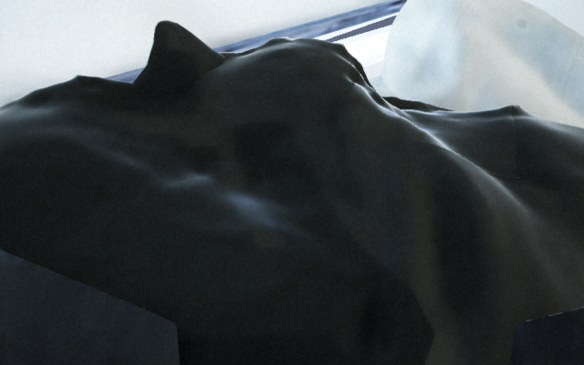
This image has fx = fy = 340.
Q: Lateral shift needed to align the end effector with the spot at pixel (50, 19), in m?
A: 0.149 meters left.
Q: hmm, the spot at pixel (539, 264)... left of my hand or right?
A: Right.
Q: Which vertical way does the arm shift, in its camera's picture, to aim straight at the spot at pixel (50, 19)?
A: Up.
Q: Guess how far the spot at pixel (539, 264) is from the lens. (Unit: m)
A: About 0.102 meters.
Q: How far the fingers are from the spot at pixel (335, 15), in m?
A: About 0.315 meters.
